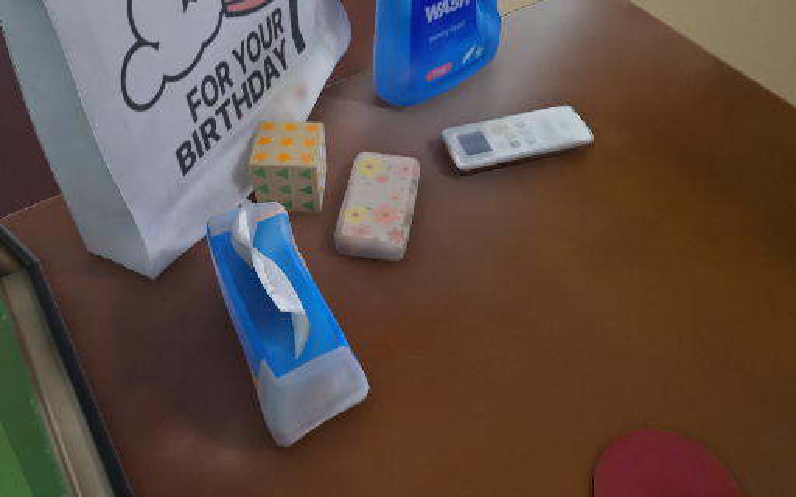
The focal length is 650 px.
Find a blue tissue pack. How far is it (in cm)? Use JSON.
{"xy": [251, 257], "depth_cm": 38.2}
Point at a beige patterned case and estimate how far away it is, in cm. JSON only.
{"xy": [364, 221], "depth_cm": 51.9}
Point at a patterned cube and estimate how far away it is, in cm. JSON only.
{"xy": [289, 174], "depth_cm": 51.7}
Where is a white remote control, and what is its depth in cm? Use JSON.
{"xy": [515, 140], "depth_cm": 59.1}
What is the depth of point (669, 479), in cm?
41.1
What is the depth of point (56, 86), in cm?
39.0
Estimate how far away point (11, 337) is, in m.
0.411
